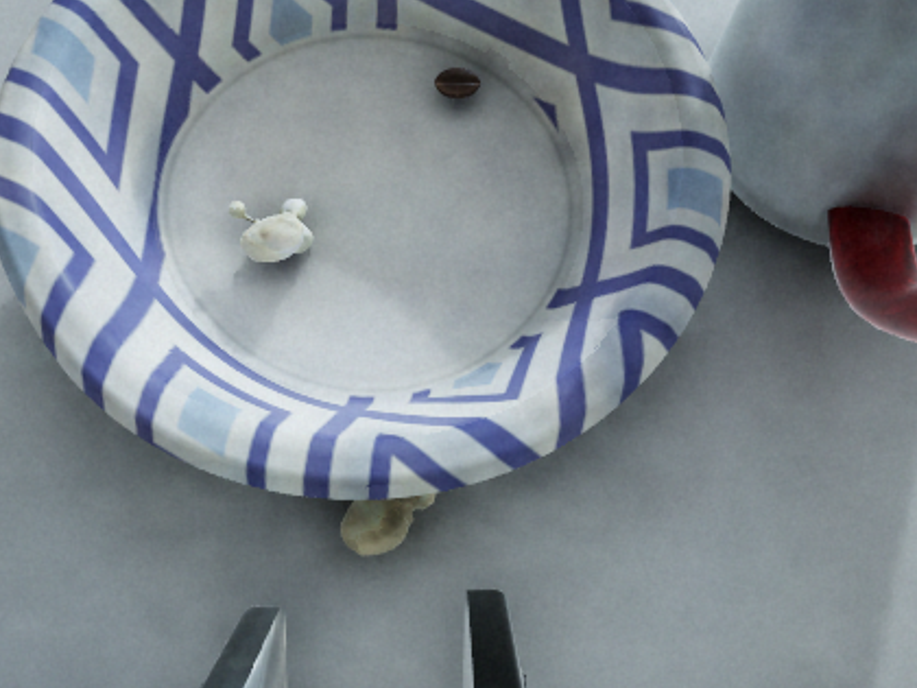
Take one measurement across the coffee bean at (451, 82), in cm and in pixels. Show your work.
Actual size: about 1.2 cm
Edges: (434, 82), (480, 82)
Size in the image = 480 - 434 = 46 px
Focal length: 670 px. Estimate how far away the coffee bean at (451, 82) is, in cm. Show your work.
Distance = focal length * actual size / size in the image = 670 * 1.2 / 46 = 17.5 cm
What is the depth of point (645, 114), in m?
0.148
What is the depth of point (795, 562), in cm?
14.6
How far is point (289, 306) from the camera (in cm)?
16.2
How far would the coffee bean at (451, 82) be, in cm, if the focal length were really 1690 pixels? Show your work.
Distance = focal length * actual size / size in the image = 1690 * 1.2 / 46 = 44.1 cm
